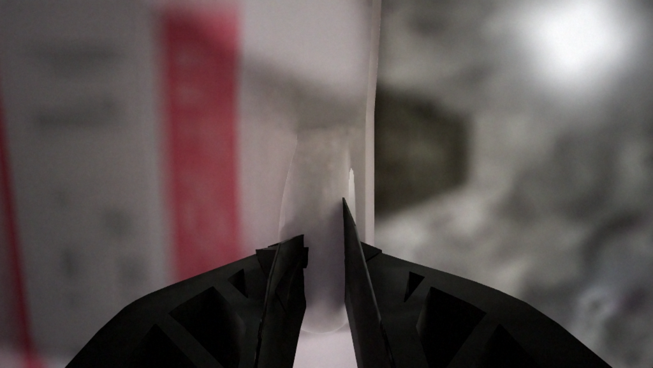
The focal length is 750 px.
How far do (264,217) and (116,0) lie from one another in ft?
0.153

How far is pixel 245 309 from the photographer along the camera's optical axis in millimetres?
87

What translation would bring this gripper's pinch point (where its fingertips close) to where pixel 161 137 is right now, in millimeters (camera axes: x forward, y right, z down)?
(9, -30, -17)

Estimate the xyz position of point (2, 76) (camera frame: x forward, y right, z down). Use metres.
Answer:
(0.141, -0.061, -0.020)

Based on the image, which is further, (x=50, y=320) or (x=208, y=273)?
(x=50, y=320)

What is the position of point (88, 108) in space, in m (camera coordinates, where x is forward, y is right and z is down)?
(0.140, -0.045, -0.014)

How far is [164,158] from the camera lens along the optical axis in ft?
0.457

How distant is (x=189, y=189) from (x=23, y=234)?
0.124 ft

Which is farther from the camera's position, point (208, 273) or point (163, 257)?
point (163, 257)

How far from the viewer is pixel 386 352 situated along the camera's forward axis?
0.079 meters

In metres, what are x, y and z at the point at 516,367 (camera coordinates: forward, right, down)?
(0.082, 0.021, 0.020)

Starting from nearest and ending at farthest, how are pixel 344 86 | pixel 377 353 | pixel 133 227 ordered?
pixel 377 353, pixel 344 86, pixel 133 227

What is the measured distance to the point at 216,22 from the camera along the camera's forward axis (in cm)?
13.0

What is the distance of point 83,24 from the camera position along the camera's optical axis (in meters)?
0.136

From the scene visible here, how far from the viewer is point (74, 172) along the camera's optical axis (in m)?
0.145

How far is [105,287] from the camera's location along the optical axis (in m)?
0.152

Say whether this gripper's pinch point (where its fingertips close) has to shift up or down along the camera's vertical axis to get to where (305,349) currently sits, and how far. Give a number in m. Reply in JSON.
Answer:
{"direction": "down", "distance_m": 0.023}

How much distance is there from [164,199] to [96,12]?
0.036 meters

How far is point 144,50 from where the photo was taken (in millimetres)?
135

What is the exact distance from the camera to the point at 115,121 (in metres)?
0.140

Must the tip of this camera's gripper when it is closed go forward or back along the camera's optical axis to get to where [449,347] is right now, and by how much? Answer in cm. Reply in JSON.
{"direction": "back", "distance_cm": 3.2}

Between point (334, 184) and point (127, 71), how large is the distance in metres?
0.048

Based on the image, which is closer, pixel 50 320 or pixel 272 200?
pixel 272 200

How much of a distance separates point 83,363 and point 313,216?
0.045 meters

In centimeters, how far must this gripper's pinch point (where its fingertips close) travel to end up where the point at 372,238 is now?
1.3

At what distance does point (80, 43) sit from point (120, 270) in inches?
1.77

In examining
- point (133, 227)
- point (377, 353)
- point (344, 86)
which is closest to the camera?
point (377, 353)
